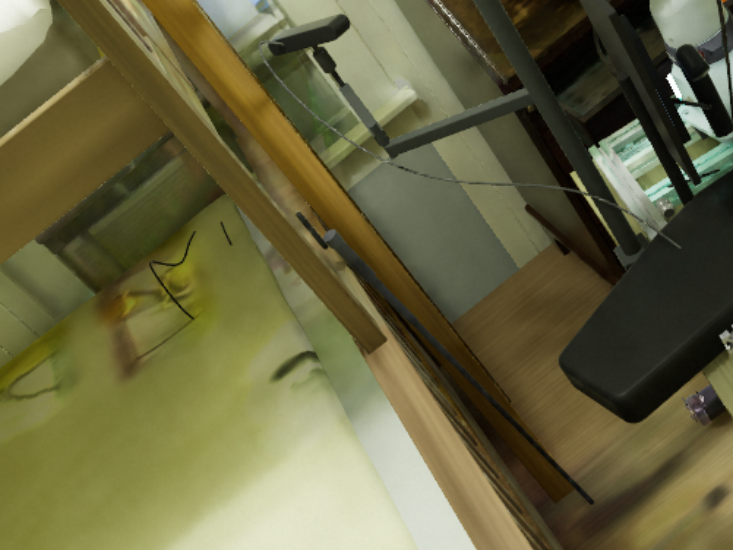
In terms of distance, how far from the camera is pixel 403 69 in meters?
2.831

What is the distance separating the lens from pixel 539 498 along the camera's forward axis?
260.7 centimetres

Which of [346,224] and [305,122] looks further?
[305,122]

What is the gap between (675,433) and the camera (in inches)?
99.05

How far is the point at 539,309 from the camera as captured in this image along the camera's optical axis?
3.060 metres

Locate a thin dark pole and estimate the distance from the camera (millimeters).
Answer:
(407, 315), 2086 millimeters

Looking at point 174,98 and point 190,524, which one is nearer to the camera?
point 174,98

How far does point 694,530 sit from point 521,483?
475mm

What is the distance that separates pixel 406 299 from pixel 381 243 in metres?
0.140

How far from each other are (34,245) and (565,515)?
141.7 cm

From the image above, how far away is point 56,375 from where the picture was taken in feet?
8.344

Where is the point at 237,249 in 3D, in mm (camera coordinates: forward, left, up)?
(2474, 285, 56)

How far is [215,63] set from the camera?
1.840 m

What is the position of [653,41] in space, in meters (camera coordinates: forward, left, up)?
(2.374, -0.611, 0.497)

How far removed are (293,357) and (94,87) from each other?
2.470ft

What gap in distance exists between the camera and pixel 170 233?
9.201ft

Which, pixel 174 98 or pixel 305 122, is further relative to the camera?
pixel 305 122

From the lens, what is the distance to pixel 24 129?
147.4cm
